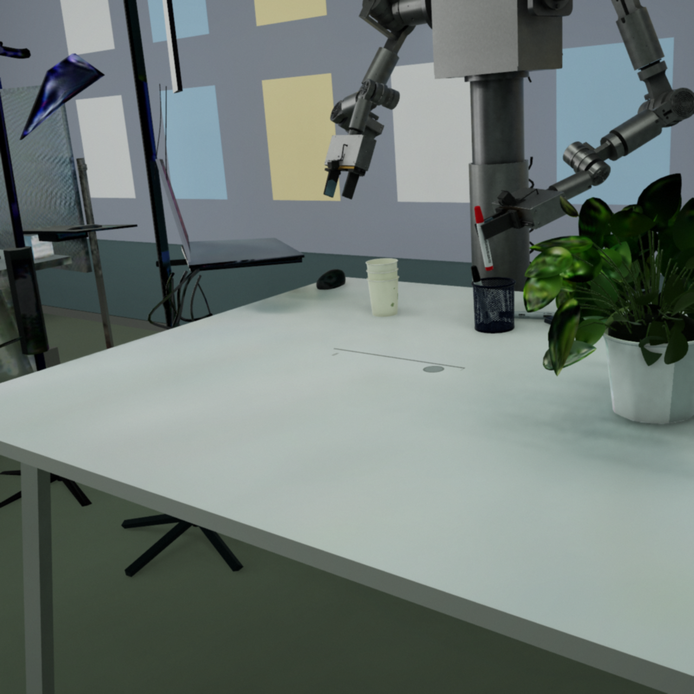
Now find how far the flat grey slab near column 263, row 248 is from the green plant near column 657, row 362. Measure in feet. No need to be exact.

4

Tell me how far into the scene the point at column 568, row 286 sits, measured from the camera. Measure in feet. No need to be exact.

4

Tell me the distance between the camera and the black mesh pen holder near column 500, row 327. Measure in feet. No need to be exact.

6

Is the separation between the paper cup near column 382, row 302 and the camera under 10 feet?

yep

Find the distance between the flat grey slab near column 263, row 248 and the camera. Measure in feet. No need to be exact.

7

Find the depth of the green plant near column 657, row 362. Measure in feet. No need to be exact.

4

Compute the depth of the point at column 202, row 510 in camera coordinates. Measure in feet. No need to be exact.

3

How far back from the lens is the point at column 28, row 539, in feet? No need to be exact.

5

